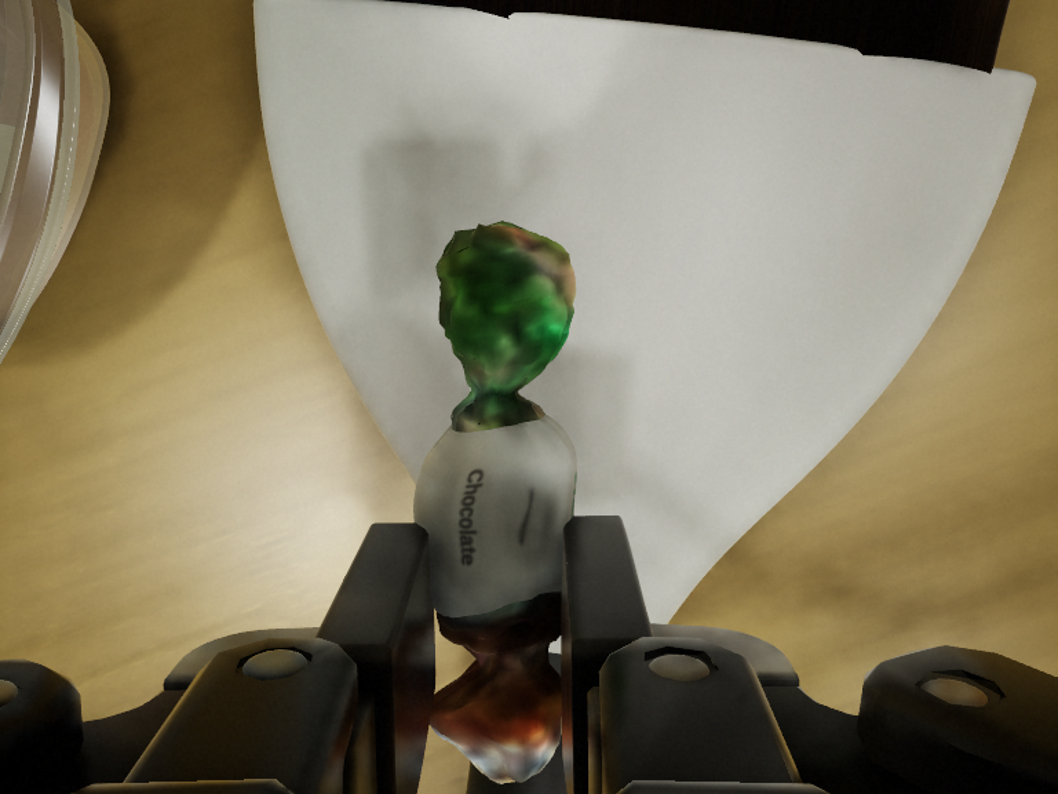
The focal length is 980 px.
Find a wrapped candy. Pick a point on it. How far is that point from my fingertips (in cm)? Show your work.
Where the fingertips would meet: pixel (497, 604), depth: about 11.9 cm
Wrapped candy: pixel (509, 451), depth: about 11.1 cm
Ahead = object depth - fingertip depth = 11.1 - 11.9 = -0.8 cm
Right of the fingertips: about 0.2 cm
Down from the fingertips: about -1.9 cm
Total distance = sqrt(ahead^2 + right^2 + down^2) = sqrt((-0.8)^2 + 0.2^2 + (-1.9)^2) = 2.1 cm
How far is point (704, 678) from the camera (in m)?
0.070
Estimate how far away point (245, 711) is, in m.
0.065
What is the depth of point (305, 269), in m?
0.191
